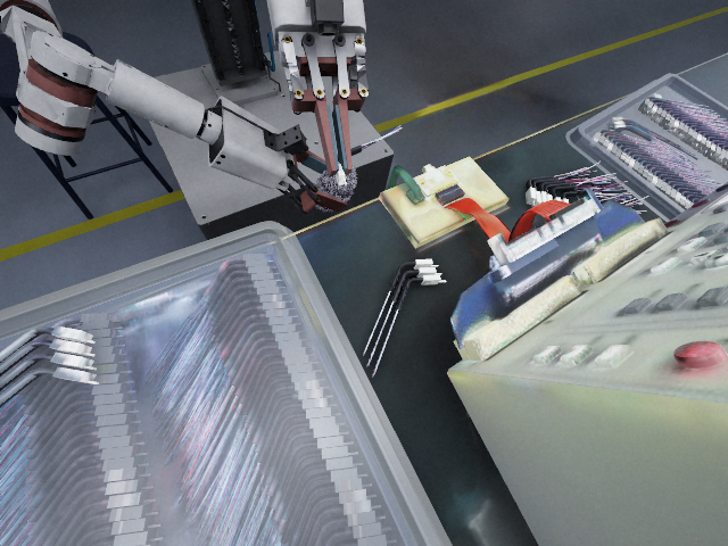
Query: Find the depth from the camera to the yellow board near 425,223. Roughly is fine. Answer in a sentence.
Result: Judging by eye, the yellow board near 425,223 is 14 inches from the camera.
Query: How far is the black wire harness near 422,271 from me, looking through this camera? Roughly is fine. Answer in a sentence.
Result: Measured from the camera, the black wire harness near 422,271 is 13 inches away.
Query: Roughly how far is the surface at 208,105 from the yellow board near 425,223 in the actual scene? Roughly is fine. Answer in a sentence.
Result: A string stretched from the surface at 208,105 to the yellow board near 425,223 would measure 34 inches.
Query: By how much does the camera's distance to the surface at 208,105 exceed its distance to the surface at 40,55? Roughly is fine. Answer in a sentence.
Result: The depth gap between the surface at 40,55 and the farther surface at 208,105 is 26 inches.
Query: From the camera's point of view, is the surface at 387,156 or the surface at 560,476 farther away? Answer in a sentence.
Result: When the surface at 560,476 and the surface at 387,156 are compared by camera distance, the farther is the surface at 387,156.
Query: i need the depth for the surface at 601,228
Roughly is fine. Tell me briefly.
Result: The depth at the surface at 601,228 is 10 inches.
